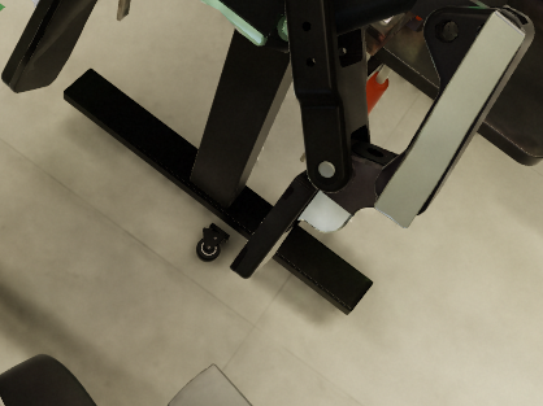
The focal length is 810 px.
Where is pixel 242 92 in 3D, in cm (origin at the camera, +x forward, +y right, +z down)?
(105.2, -3.8, -14.5)

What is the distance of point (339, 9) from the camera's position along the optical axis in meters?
0.204

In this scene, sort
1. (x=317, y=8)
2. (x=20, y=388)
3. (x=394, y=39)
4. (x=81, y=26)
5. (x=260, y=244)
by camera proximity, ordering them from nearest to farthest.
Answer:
(x=317, y=8)
(x=260, y=244)
(x=81, y=26)
(x=394, y=39)
(x=20, y=388)

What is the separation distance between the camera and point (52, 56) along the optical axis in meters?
0.252

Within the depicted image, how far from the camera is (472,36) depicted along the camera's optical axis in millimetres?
192

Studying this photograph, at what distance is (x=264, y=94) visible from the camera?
3.357ft

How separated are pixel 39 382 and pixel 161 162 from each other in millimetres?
583

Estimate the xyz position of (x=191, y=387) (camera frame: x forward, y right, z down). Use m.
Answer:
(0.652, -0.063, 0.147)

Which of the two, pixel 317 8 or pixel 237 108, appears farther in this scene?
pixel 237 108

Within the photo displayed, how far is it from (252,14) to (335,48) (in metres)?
0.026

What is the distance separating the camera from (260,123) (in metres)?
1.081

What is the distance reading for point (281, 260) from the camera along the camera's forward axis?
1.331 metres

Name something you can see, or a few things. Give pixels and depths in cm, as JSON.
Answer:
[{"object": "caster", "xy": [209, 249], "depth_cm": 137.2}]

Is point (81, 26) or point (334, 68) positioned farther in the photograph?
point (81, 26)

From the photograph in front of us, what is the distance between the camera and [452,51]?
194 millimetres

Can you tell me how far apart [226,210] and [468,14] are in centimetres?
115.5

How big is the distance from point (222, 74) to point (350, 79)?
848mm

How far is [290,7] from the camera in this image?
20.2 cm
